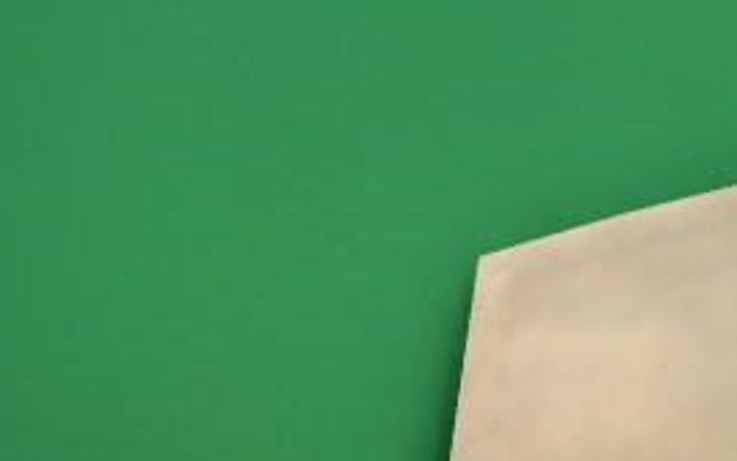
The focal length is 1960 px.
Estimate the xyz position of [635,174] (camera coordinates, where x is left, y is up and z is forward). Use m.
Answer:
(-0.022, 0.005, 0.159)

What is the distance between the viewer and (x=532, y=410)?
5.87 inches

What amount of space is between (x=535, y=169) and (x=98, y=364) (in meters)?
0.038

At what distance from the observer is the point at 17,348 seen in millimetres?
157

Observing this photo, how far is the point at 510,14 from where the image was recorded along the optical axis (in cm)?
16.4

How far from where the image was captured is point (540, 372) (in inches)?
5.92

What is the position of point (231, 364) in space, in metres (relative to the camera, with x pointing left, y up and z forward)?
(0.011, -0.011, 0.156)

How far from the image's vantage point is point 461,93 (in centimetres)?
16.2

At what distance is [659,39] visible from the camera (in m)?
0.163

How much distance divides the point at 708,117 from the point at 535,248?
19mm

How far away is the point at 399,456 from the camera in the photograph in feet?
0.502

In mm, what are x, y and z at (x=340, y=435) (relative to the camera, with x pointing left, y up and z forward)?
(2, -16, 154)

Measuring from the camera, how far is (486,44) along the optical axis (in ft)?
0.536

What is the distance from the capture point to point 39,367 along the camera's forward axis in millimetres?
156
